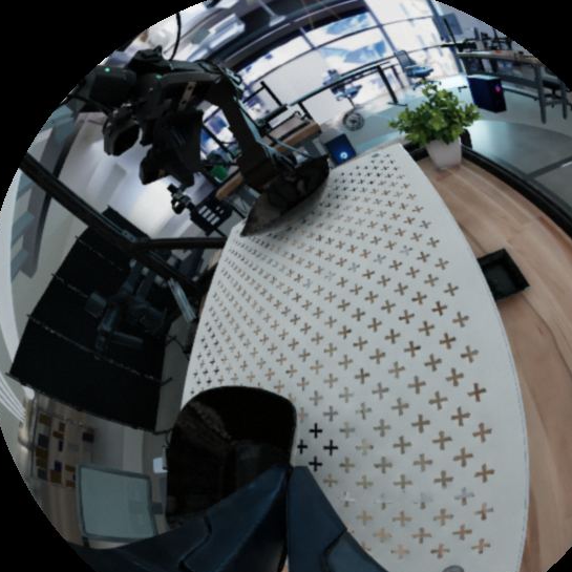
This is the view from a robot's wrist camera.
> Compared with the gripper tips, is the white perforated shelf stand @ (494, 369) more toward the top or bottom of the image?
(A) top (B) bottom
A
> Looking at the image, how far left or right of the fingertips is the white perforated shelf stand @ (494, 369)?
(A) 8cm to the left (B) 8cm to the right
B
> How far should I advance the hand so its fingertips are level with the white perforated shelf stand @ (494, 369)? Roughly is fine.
1cm
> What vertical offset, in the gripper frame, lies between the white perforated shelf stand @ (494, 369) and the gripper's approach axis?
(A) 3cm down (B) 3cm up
B
